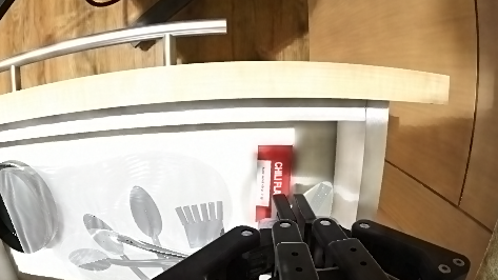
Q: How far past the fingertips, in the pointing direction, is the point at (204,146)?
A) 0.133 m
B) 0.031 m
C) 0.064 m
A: C)
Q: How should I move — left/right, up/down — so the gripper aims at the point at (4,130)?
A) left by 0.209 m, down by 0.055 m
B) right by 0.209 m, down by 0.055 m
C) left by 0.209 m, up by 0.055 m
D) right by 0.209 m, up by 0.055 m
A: C)
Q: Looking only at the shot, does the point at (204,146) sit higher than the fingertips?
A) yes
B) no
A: A)
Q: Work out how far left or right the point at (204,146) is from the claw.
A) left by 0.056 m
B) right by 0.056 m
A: A)
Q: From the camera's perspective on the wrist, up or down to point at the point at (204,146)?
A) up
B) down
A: A)
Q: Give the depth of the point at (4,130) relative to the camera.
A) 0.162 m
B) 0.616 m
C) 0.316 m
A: A)
